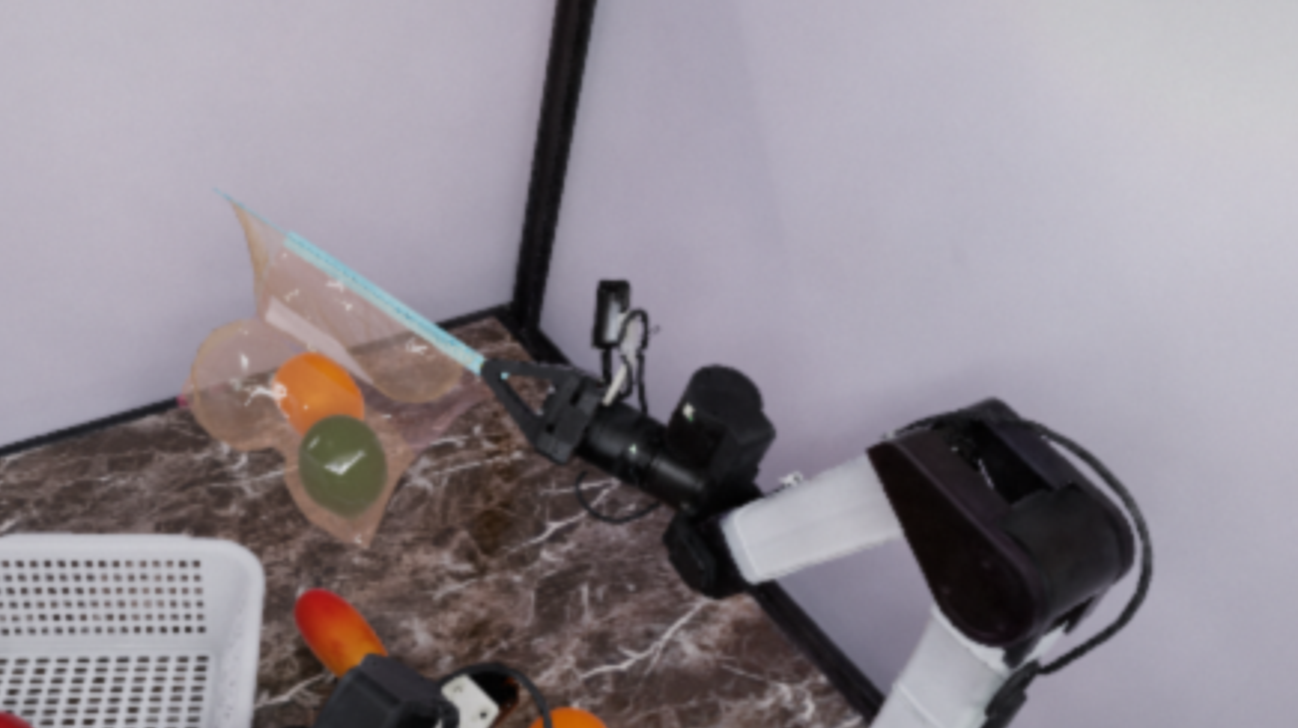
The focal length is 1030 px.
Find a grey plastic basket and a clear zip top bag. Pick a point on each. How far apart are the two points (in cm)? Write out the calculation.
Grey plastic basket: at (231, 663), depth ≈ 81.3 cm
Clear zip top bag: at (234, 398), depth ≈ 76.3 cm
Difference across the image ≈ 20.9 cm
Depth difference = 81.3 - 76.3 = 5.0 cm
Straight-line distance = √(difference across the image² + depth difference²) = √(20.9² + 5.0²) = 21.5 cm
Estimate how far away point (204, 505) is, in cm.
100.1
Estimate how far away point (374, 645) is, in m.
0.865
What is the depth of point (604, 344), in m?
0.797
